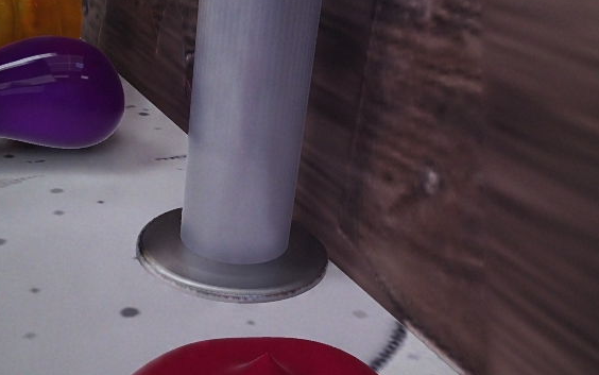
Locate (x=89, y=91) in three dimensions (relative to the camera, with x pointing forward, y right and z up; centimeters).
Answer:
(20.3, -5.8, 2.6)

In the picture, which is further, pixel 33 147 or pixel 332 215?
pixel 33 147

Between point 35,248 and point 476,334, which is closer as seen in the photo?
point 476,334

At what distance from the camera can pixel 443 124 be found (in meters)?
0.14

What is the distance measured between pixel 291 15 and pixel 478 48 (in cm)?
3.8

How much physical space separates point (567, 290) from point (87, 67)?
14.1 cm

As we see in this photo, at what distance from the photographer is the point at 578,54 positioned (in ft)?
0.38

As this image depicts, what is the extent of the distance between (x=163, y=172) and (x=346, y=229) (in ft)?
0.22

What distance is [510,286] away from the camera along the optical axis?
131 millimetres

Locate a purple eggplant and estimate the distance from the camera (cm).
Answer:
(52, 85), 19.8 cm

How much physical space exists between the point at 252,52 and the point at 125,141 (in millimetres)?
100

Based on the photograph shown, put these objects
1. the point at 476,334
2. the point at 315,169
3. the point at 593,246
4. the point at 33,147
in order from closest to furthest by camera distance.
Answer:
the point at 593,246, the point at 476,334, the point at 315,169, the point at 33,147

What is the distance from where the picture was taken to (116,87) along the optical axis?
0.21 metres

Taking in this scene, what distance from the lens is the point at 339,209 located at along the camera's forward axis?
0.574 ft

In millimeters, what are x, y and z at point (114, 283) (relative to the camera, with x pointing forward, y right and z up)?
(158, -39, -20)

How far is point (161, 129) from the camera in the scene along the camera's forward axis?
0.25 metres

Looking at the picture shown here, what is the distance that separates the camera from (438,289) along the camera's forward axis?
14.8cm

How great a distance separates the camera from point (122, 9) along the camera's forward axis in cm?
29.4
